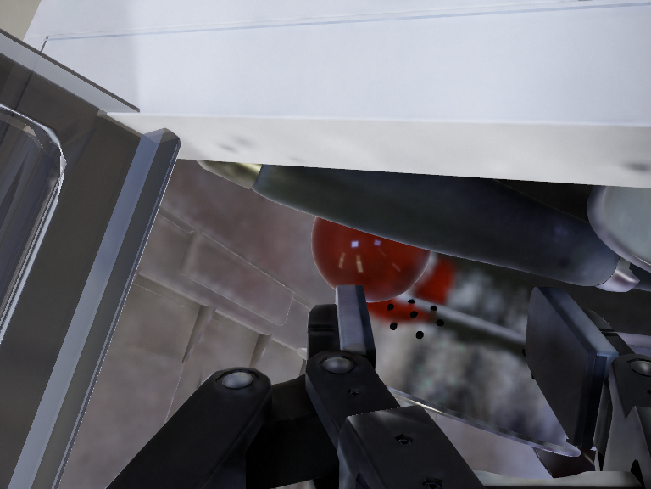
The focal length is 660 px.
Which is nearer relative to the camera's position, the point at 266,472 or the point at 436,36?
the point at 436,36

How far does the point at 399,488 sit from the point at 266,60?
0.218ft

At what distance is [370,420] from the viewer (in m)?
0.097

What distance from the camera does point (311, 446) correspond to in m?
0.117

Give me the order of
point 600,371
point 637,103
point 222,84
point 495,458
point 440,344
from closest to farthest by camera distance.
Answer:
point 637,103, point 222,84, point 600,371, point 440,344, point 495,458

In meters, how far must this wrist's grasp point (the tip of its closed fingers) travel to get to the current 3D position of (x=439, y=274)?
0.050

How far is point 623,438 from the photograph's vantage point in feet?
0.348

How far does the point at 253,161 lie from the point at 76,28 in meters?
0.047

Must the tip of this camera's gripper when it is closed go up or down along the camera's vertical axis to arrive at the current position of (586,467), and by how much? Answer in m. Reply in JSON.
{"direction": "down", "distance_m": 0.078}

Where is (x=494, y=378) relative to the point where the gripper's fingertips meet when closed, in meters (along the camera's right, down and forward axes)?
(0.020, 0.019, 0.023)

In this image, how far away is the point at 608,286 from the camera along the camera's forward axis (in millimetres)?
157

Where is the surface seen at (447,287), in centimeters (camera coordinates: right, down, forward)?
(4.0, 1.4, 21.5)

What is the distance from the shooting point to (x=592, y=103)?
3.10 inches

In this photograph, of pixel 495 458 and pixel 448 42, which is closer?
pixel 448 42

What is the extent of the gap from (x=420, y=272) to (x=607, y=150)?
118mm

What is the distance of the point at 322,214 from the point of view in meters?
0.138

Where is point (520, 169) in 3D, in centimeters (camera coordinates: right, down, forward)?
(2.8, -1.1, 9.4)

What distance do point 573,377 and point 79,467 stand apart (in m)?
0.126

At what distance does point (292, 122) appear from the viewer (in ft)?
0.327

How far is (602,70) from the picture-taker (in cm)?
8.0

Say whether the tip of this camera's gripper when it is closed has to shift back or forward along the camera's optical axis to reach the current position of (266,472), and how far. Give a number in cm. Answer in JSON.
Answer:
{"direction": "back", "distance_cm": 5.4}

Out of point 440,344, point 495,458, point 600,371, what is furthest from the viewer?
point 495,458

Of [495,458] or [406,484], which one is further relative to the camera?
[495,458]

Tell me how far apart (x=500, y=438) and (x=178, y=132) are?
0.276m

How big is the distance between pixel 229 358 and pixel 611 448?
140mm

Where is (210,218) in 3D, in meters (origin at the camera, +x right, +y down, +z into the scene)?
(-0.034, -0.008, 0.196)

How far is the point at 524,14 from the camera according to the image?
0.087 meters
